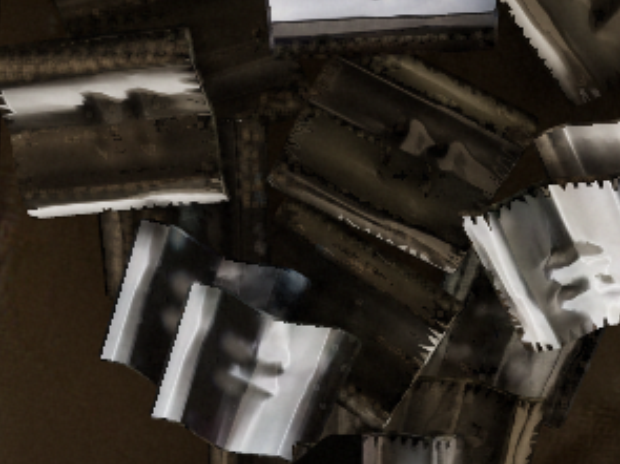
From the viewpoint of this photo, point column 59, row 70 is 104 mm away.
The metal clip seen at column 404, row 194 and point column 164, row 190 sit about 20 mm from each other.
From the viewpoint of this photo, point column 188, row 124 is 105 mm away.
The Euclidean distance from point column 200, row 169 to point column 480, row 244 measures 23 mm.
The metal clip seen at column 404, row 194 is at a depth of 108 mm.
